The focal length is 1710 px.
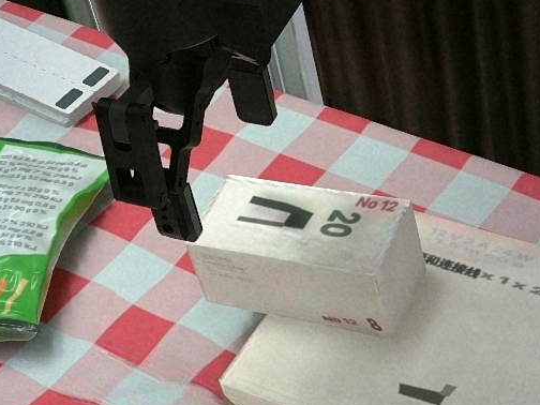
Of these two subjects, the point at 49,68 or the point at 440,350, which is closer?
the point at 440,350

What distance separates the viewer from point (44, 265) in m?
1.099

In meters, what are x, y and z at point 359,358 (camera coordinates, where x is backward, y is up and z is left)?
(-0.984, -0.090, -0.051)

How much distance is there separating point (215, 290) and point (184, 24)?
0.264 m

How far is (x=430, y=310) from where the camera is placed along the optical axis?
99.8cm

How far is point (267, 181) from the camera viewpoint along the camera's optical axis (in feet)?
3.365

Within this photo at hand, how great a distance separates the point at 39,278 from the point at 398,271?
24.7 centimetres

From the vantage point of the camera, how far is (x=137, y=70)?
2.706 feet

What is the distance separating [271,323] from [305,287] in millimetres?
43

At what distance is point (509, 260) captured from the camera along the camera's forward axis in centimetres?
101.2

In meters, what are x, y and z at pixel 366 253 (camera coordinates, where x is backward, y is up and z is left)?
(-0.962, -0.029, -0.054)

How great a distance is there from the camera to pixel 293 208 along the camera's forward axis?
1.003 metres

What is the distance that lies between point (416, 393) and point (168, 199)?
0.200m

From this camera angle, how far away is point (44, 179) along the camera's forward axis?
116.0 cm

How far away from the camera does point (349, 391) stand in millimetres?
968

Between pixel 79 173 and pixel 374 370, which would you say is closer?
pixel 374 370

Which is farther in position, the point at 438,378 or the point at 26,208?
the point at 26,208

